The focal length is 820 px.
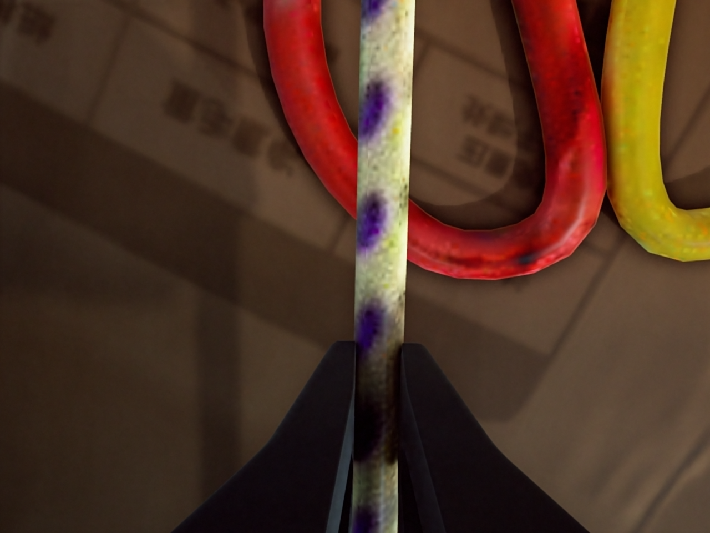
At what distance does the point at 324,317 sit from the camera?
0.533 feet

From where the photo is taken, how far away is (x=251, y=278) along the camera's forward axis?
0.161 metres

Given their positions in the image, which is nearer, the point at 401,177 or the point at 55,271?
the point at 401,177

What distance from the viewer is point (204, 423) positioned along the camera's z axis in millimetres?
167

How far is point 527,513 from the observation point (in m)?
0.069

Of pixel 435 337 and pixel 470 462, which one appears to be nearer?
pixel 470 462

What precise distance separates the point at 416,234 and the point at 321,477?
0.078 meters

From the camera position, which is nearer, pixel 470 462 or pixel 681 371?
pixel 470 462

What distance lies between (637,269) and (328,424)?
9.5 cm

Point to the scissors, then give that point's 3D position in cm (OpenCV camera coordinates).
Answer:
(587, 151), at (4.1, -2.0, 14.3)

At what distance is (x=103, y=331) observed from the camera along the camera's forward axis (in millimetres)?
165

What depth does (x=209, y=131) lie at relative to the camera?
15.6cm

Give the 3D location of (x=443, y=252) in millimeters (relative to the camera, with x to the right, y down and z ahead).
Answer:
(16, -2, 148)

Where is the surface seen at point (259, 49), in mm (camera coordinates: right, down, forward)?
(-18, -40, 152)

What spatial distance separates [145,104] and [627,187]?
0.091 metres

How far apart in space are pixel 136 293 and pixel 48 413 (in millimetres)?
33

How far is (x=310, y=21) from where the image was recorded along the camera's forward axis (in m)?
0.141

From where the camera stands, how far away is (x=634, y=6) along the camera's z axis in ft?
0.453
